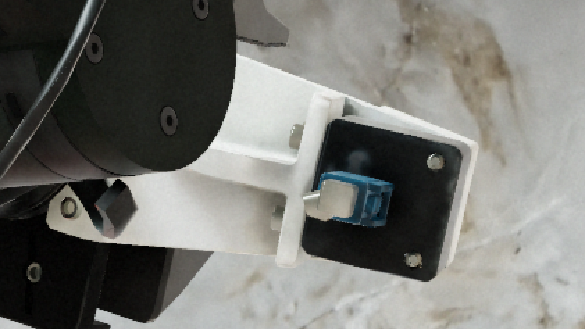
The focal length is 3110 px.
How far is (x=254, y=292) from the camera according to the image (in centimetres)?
101.2

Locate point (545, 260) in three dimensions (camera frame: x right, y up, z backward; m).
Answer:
(0.083, -0.031, -1.020)

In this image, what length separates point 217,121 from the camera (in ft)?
2.032

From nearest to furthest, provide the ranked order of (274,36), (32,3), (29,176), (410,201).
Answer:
(32,3)
(29,176)
(410,201)
(274,36)

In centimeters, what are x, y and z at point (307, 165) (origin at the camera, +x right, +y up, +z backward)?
(0.3, 0.0, -67.5)

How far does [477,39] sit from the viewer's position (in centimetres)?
105.8

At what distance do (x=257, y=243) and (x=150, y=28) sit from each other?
10.9cm

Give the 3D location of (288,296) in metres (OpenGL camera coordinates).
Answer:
(-0.001, -0.043, -1.012)

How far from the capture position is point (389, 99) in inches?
41.21

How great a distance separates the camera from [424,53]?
1.055m

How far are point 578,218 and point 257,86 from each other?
34.7 centimetres

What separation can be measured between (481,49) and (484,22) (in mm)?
10

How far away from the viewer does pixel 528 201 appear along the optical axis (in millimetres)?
1030

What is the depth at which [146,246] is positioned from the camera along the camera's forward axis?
0.736 metres

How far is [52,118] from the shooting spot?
0.589 meters

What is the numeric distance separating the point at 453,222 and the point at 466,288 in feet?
1.081

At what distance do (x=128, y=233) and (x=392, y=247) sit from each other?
6.6cm

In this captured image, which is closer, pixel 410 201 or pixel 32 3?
pixel 32 3

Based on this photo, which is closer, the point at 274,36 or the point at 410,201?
the point at 410,201

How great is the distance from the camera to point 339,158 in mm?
673

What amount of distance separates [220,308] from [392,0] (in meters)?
0.130

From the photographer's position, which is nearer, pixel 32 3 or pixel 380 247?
pixel 32 3

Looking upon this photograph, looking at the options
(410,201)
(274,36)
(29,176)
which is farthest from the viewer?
(274,36)
